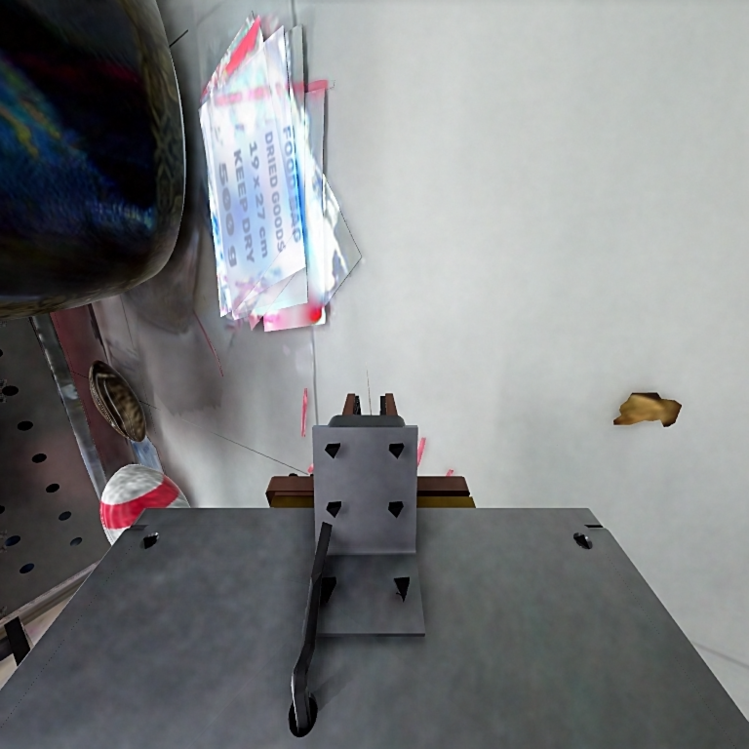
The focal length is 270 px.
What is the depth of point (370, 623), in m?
0.061
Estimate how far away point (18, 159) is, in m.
0.242
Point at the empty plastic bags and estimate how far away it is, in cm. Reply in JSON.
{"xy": [215, 78], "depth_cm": 33.4}
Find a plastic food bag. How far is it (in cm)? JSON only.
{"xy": [235, 147], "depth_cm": 33.3}
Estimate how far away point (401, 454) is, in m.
0.070
